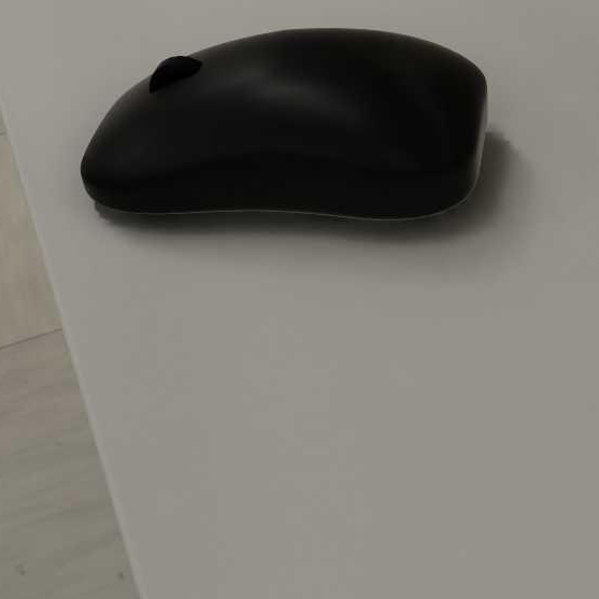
[request] What's the straight distance from the desk mouse seen at (329,116) over to the spot at (473,244) (millimeters)? Return JSON.
[reply] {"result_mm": 49}
[request] Can you tell how far the desk mouse seen at (329,116) is from the camera (millimeters)? Return JSON.
[reply] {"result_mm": 287}
[request] Say how far the spot at (526,300) is from the spot at (107,89). Measure in millimeters. Return JSON.
[reply] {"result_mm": 164}
[request] i need the depth for the spot at (526,300)
Measure in millimeters. Return JSON.
[reply] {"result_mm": 276}
[request] Distance of the spot at (447,200) relative to the spot at (444,63) (millimeters)? Return JSON.
[reply] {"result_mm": 39}
